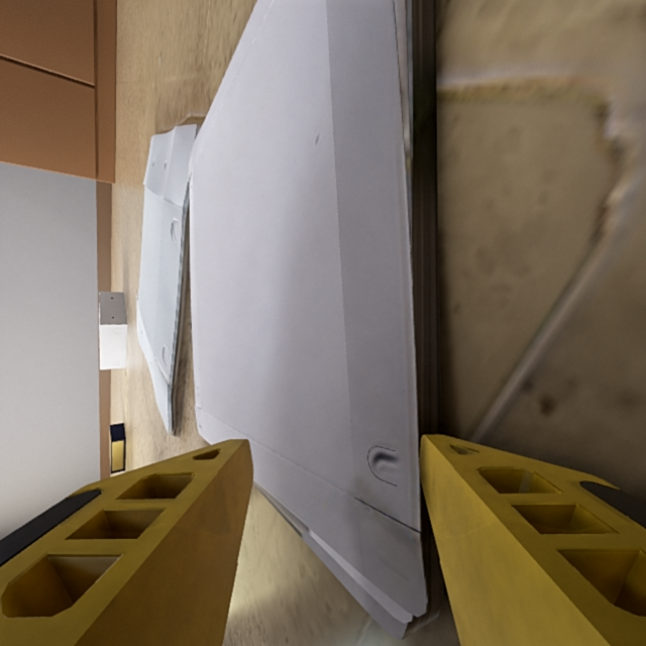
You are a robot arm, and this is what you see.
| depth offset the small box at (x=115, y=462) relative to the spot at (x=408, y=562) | 1190 millimeters |
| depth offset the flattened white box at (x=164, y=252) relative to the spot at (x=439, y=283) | 287 millimeters |
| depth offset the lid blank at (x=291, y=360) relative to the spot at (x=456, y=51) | 45 millimeters |
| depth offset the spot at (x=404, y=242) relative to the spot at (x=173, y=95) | -344 millimeters |
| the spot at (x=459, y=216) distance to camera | 96 millimeters |
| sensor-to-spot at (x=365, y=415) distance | 103 millimeters |
